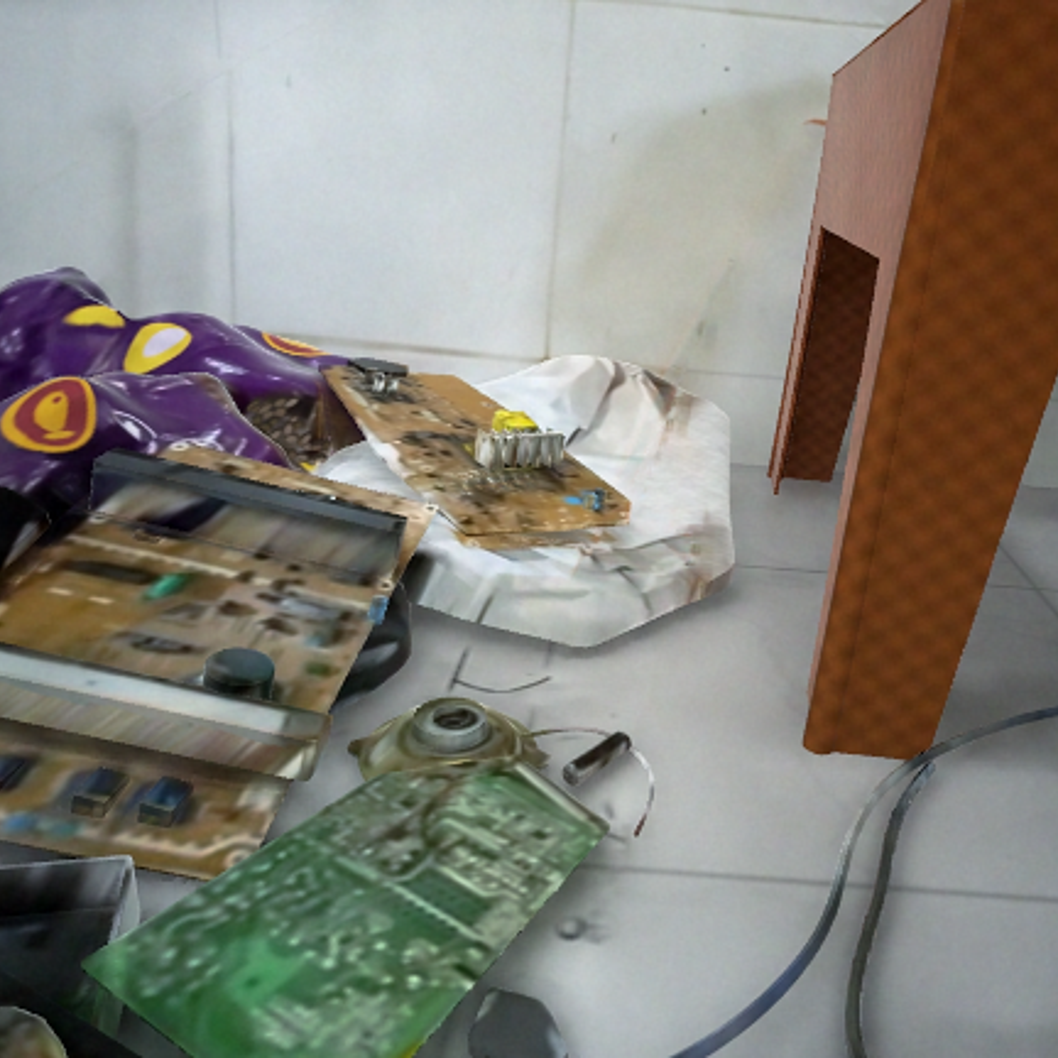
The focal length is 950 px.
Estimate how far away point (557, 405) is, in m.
0.851
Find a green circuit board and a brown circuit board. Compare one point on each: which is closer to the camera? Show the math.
Green circuit board: pixel (361, 978), depth ≈ 32.4 cm
Brown circuit board: pixel (175, 625), depth ≈ 49.5 cm
Comparison: 32.4 < 49.5
Closer: green circuit board
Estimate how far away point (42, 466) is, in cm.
55.4
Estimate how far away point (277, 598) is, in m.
0.524
